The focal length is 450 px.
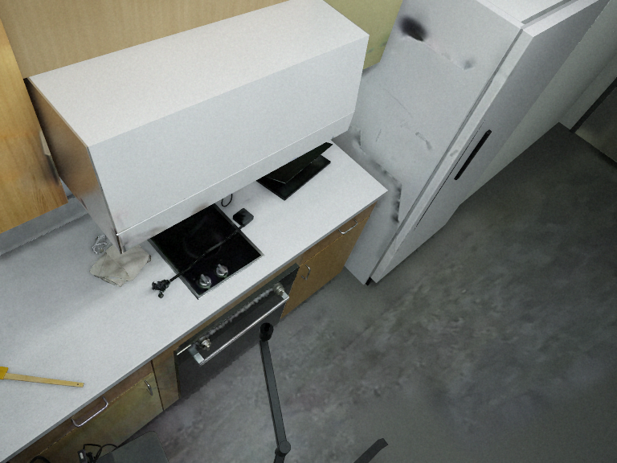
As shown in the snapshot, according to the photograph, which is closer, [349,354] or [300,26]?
[300,26]

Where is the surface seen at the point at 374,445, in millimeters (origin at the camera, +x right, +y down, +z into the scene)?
(333, 1077, 2255)

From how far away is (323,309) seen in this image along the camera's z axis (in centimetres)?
263.5

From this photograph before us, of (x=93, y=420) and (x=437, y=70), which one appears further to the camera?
(x=437, y=70)

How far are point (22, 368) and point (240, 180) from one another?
0.888 m

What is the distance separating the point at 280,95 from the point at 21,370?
1.110 meters

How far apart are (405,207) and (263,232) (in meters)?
0.772

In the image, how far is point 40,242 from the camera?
157.2cm

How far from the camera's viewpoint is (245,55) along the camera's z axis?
99.9 centimetres

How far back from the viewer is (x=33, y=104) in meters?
0.899

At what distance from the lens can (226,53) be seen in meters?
0.989

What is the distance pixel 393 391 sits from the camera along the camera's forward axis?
7.986 feet

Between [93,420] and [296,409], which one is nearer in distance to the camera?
[93,420]

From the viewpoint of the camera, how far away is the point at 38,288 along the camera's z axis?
1.479 meters

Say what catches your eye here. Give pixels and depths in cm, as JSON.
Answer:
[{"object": "cupboard door", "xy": [305, 281], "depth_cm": 224.1}, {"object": "beige folded cloth", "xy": [112, 263], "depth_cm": 156.9}, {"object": "fridge door", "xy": [468, 134], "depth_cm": 173.9}, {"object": "yellow spatula", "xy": [22, 377], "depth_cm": 131.3}]

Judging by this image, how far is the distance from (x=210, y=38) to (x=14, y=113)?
42.8cm

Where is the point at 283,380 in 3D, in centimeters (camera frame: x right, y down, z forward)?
(-13.3, 78.1, 235.0)

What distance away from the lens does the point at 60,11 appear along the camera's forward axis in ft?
2.584
